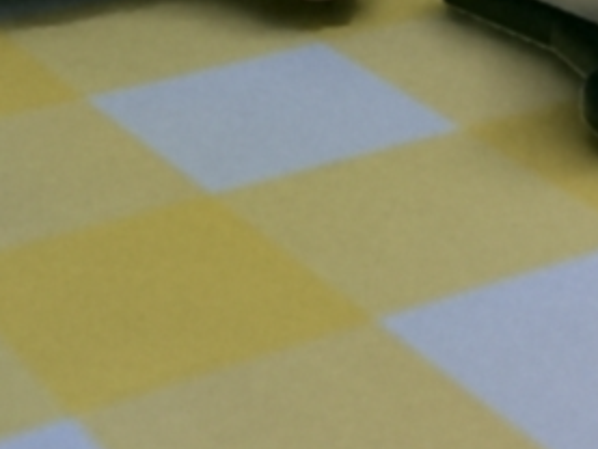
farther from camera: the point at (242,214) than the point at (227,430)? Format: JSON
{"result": true}

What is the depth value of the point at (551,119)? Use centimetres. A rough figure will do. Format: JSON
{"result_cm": 17}

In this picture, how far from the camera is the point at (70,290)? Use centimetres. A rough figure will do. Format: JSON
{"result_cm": 13}

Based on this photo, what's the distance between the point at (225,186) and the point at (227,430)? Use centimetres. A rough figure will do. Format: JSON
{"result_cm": 4}

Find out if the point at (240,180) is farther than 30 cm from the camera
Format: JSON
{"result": false}

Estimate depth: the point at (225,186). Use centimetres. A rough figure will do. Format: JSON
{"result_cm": 15}

